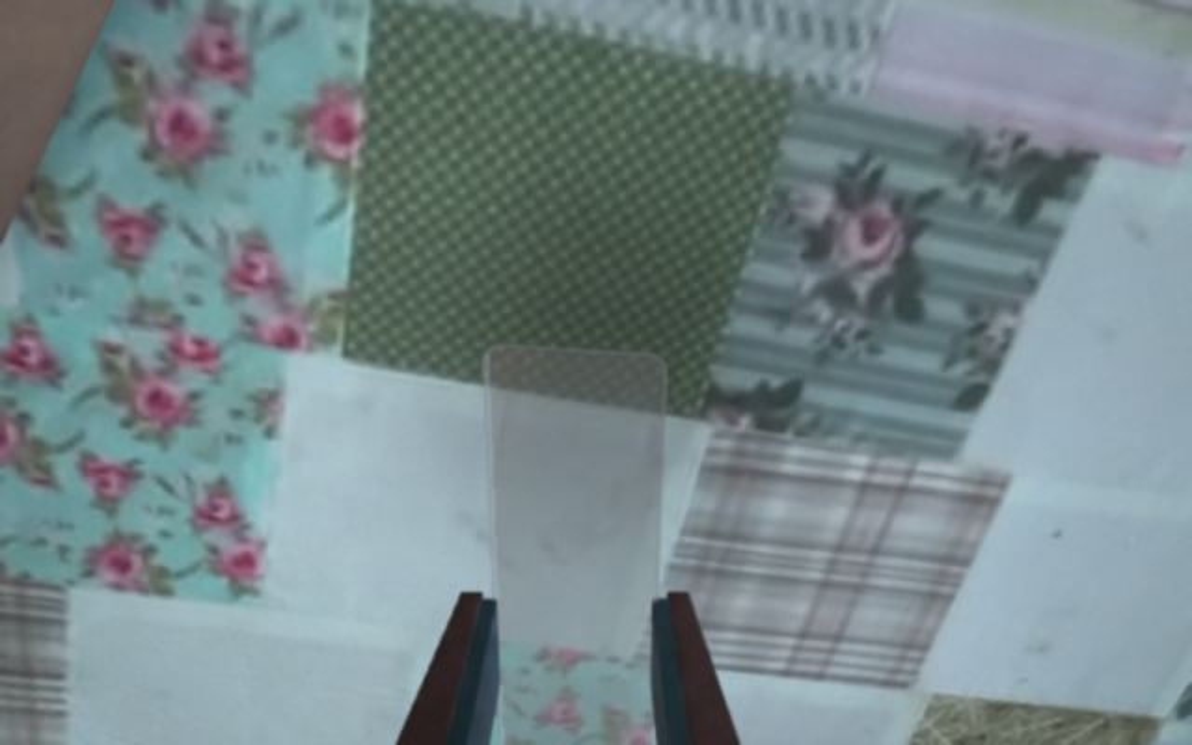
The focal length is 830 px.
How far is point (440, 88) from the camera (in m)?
0.175
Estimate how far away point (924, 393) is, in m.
0.212
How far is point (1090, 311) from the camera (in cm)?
20.4
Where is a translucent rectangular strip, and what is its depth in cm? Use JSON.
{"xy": [568, 606], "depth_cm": 16.0}
